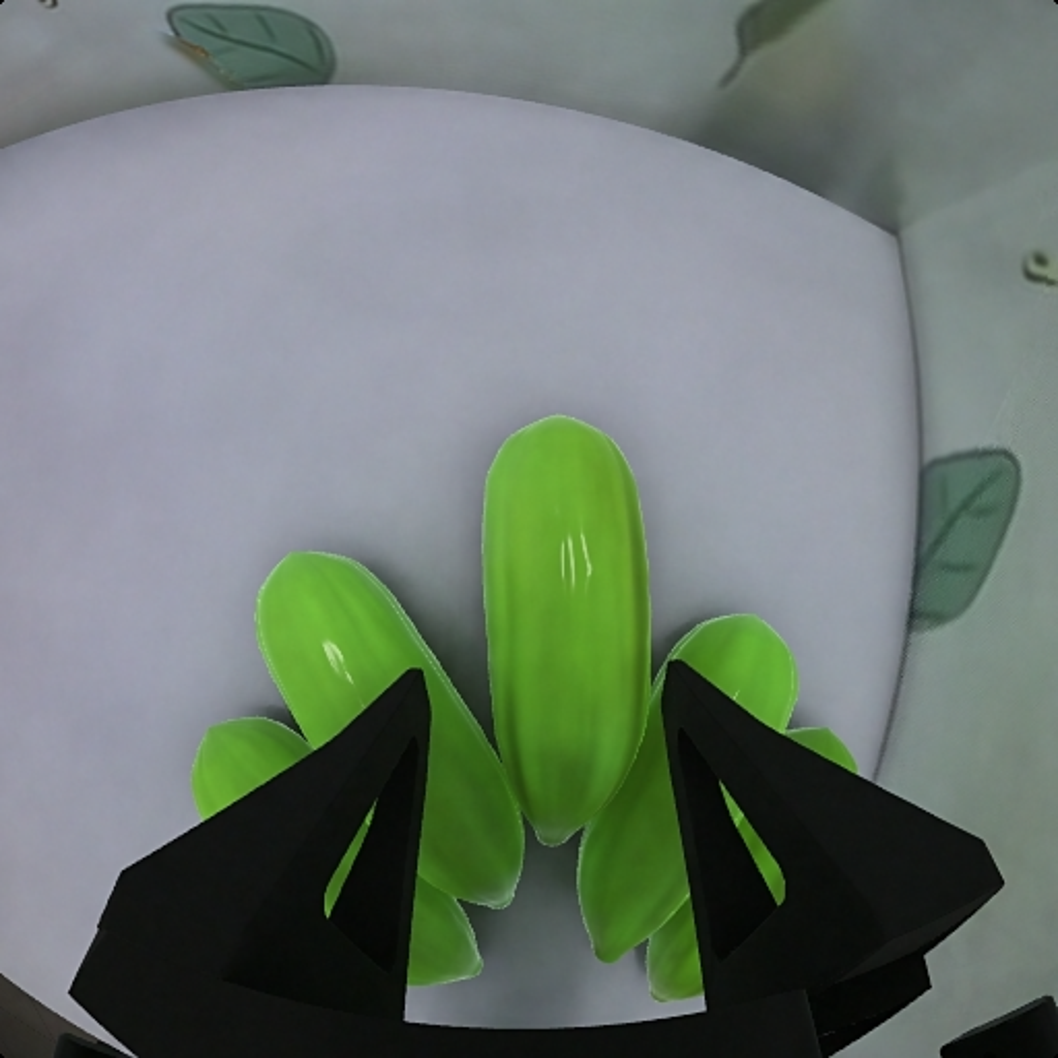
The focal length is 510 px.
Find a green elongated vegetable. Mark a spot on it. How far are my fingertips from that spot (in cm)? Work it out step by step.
Where the fingertips would meet: at (545, 687), depth ~ 10.8 cm
Green elongated vegetable: at (581, 490), depth ~ 12.9 cm
Forward = object depth - fingertip depth = 12.9 - 10.8 = 2.1 cm
Right of the fingertips ~ 1.0 cm
Down from the fingertips ~ -4.4 cm
Distance = sqrt(forward**2 + right**2 + down**2) = sqrt(2.1**2 + 1.0**2 + (-4.4)**2) = 5.0 cm
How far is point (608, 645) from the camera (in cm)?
12.4
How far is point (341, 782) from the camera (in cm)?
6.0
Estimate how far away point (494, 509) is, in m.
0.139
